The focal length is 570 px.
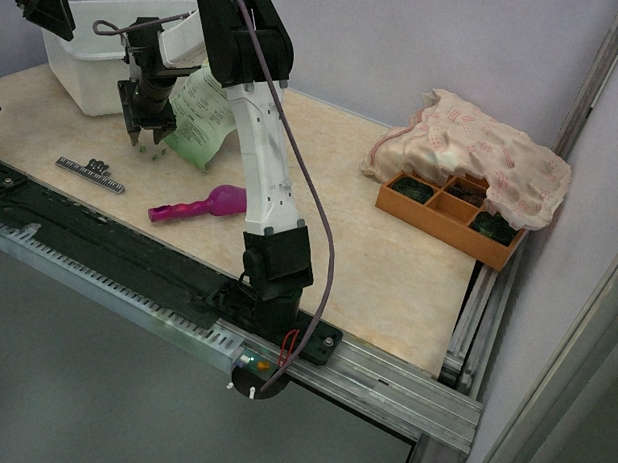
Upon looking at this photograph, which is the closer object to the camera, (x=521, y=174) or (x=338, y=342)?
(x=338, y=342)

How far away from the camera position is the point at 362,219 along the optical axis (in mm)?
1103

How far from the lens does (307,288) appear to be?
0.919 meters

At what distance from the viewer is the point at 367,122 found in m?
1.448

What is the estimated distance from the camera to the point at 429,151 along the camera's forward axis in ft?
3.689

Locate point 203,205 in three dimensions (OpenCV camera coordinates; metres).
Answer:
(-0.186, -0.046, 1.008)

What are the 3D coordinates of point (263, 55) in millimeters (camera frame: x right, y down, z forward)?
(-56, -219, 713)

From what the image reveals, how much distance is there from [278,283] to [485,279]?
0.456m

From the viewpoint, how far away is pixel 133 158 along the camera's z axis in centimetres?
112.7

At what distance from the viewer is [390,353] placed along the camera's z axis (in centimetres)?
84.0

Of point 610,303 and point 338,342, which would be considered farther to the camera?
point 338,342

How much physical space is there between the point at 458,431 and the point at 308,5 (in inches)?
42.59

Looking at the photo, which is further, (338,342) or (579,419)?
(338,342)

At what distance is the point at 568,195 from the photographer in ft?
3.399

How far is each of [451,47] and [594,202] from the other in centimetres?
76.2

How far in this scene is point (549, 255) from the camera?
2.947ft

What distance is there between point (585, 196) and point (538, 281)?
152 mm
